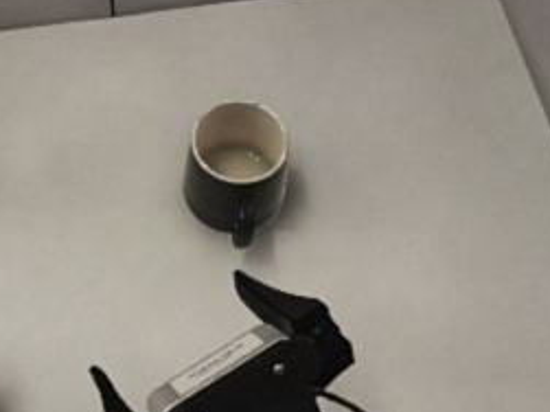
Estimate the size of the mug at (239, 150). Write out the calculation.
True size ~ 11.6 cm
Endpoints: (225, 231), (248, 100)
Size in the image = sqrt((248 - 225)**2 + (231 - 100)**2) = 133 px
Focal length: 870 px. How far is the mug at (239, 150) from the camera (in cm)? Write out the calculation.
Depth = focal length * true size / size in the image = 870 * 11.6 / 133 = 75.9 cm
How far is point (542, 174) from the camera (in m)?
0.828
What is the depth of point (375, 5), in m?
0.909
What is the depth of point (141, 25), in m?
0.895
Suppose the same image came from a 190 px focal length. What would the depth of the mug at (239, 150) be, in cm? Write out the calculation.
Depth = focal length * true size / size in the image = 190 * 11.6 / 133 = 16.6 cm
